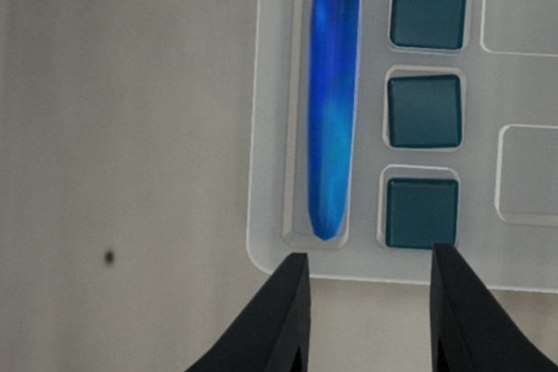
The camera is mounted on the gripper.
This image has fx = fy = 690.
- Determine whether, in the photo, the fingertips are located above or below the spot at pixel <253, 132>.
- In the photo, the fingertips are below the spot at pixel <253, 132>.
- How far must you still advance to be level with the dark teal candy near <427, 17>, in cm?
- The dark teal candy near <427, 17> is 8.9 centimetres ahead.
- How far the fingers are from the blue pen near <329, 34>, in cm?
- 8.4 centimetres away.
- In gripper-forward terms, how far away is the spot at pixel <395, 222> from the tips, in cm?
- 6.3 centimetres along the approach axis.
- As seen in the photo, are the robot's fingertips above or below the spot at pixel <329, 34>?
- In the photo, the robot's fingertips are below the spot at pixel <329, 34>.
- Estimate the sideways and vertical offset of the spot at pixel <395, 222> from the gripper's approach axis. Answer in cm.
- To line the gripper up with the spot at pixel <395, 222> in its own frame, it should move 0.6 centimetres right and 4.0 centimetres down.
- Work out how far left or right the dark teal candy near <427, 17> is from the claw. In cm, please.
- Estimate: 1.4 centimetres right.
